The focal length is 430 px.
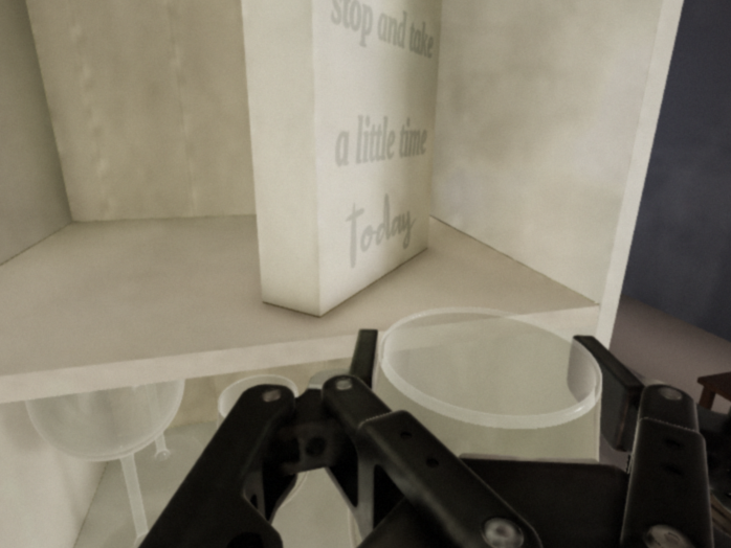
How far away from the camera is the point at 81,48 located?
1.200ft

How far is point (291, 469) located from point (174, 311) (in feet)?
0.46

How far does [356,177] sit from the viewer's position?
0.730 feet

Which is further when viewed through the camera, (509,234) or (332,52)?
(509,234)

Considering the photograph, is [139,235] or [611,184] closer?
[611,184]

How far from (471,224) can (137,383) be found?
280 millimetres

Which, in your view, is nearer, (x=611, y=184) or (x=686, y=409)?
(x=686, y=409)

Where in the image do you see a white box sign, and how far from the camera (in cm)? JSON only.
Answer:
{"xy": [322, 174], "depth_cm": 19.6}

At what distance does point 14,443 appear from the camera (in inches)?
11.47

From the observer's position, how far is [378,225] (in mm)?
254

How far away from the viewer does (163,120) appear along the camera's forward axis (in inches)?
15.70

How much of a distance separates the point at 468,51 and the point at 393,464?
13.98 inches

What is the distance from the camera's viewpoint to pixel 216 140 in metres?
0.42

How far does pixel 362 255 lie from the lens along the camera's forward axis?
0.24 meters

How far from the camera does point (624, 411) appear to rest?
12.1cm

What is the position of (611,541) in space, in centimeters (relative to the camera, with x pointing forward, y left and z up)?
(7.3, -4.2, -4.5)

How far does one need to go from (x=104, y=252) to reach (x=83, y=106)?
6.19 inches

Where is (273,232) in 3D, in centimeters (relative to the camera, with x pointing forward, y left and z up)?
(21.5, 4.6, 2.1)
